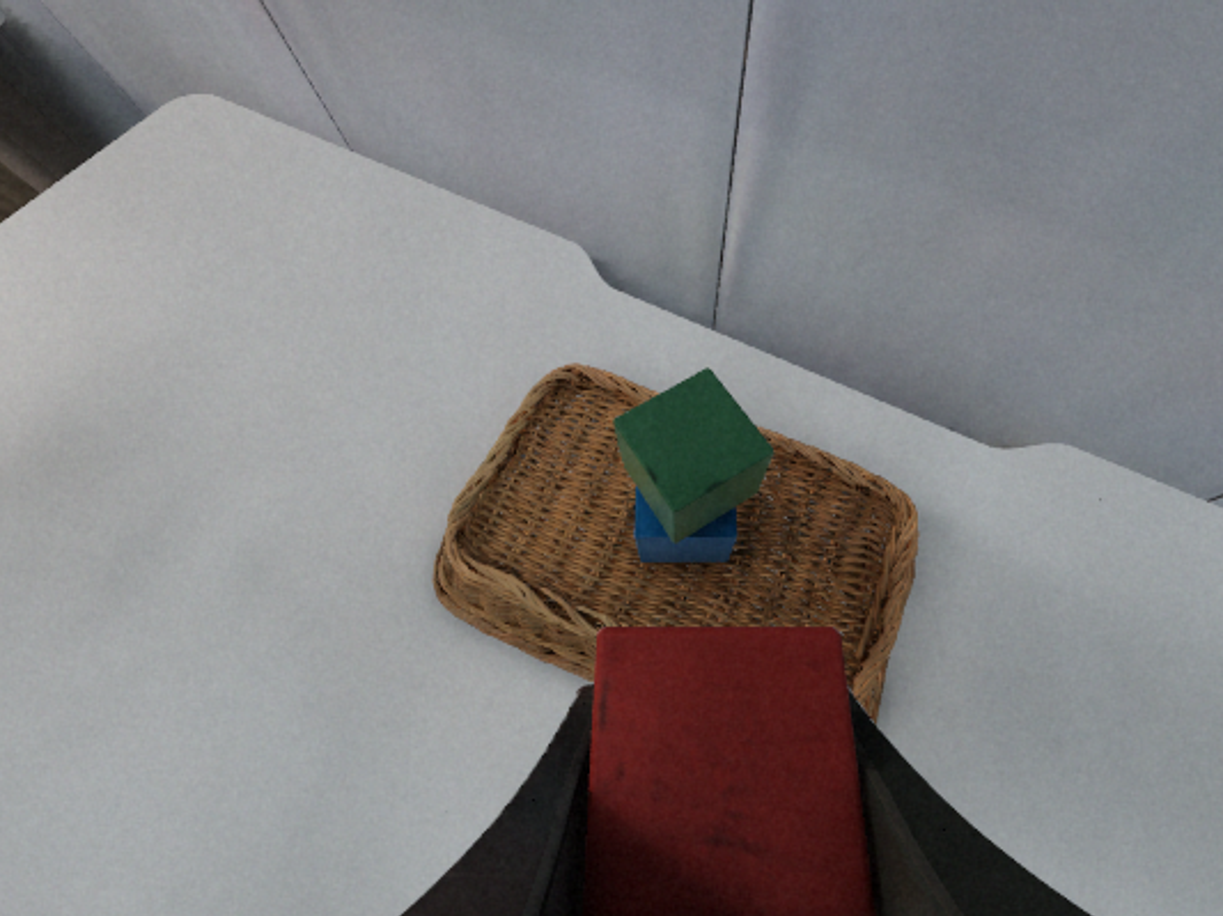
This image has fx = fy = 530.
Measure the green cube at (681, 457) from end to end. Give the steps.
Physical size ≈ 6.0 cm
Endpoints: (636, 486), (747, 417)
Size in pixels = √((747 - 636)² + (486 - 417)²) = 131 px
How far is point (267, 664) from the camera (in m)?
0.34
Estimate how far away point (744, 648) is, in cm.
10.6
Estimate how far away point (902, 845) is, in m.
0.08
